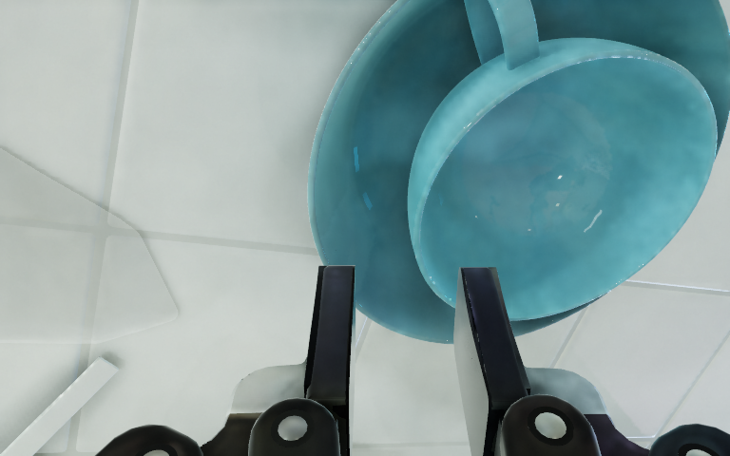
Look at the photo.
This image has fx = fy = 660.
Please say whether the blue cup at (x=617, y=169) lies to the right of the robot's hand. Return a boolean.
Answer: true
How far must the arm move sideways so the gripper is aligned with the white utensil (centimetres)?
Answer: left: 13.0
Up or down, going by the wrist camera, to point the end effector at the white utensil?
Answer: down
how far from the spot at (x=397, y=316) are the gripper tips right now
Measure in centimetres. Just the number.
Answer: 9.5
In the approach direction, what's the distance between the fingertips and the blue cup (centimetres)? Just the number.
Answer: 11.0
I need to center on the spot at (x=719, y=253). Shift left or right?
Answer: right
Follow the gripper's pointing line: does it get within 3.5 cm of the spot at (x=519, y=272)? Return a boolean.
Answer: false
